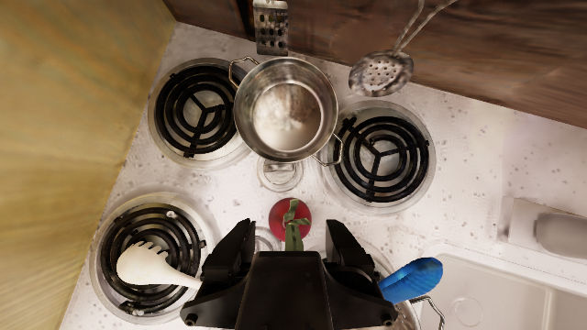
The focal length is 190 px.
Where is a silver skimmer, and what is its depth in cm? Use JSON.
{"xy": [379, 57], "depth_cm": 13.9}
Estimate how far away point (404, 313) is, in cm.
15.8
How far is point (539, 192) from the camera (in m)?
0.220
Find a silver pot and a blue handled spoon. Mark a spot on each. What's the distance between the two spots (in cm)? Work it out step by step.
Silver pot: pixel (293, 102), depth ≈ 20.9 cm
Blue handled spoon: pixel (414, 272), depth ≈ 12.8 cm
Difference in the image plane ≈ 16.4 cm
Depth difference = 20.9 - 12.8 = 8.1 cm
Straight-line distance = √(difference in the image plane² + depth difference²) = √(16.4² + 8.1²) = 18.3 cm
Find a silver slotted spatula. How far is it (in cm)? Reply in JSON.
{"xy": [262, 9], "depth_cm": 13.8}
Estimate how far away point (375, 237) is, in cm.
21.3
